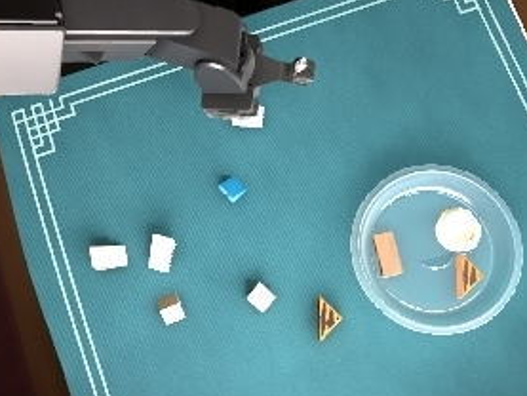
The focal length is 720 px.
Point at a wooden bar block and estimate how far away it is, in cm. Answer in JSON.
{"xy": [389, 261], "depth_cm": 99.4}
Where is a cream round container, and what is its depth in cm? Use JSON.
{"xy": [467, 235], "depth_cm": 100.9}
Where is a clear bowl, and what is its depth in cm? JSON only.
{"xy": [434, 282], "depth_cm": 100.0}
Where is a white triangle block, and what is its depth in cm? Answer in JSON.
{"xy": [118, 257], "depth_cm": 101.0}
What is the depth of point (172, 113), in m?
1.074
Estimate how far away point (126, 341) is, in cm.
98.8
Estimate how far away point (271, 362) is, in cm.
98.0
